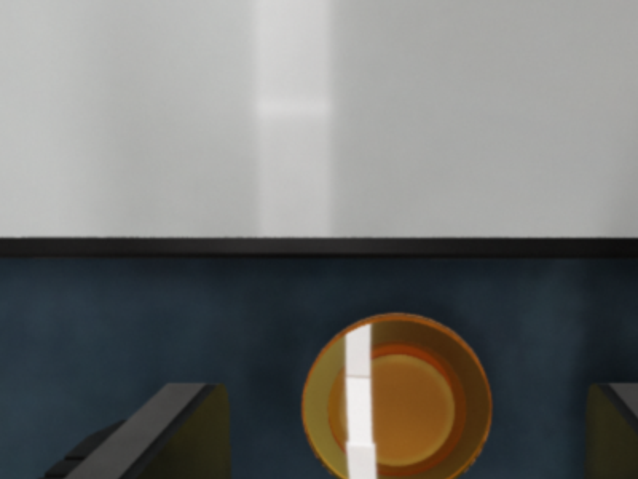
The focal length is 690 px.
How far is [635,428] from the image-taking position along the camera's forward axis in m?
0.07

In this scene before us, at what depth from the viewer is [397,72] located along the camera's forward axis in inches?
4.07

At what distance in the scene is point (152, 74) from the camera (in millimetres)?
109

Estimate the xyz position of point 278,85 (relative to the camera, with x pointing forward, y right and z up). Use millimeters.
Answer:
(106, -6, 23)

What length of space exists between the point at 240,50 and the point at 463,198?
4.0 cm

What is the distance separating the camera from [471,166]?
104 millimetres

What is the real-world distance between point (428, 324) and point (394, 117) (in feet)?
0.11

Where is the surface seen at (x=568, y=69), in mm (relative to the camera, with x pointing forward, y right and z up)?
(100, 38, 26)

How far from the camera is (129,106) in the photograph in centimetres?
11.0

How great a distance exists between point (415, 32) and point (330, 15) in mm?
13

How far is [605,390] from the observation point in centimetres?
8.2

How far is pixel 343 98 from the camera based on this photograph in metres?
0.10

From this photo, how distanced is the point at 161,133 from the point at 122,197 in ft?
0.04

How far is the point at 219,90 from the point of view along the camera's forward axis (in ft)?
0.35

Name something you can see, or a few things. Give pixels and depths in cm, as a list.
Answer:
- orange disc (386,376): 10.8 cm
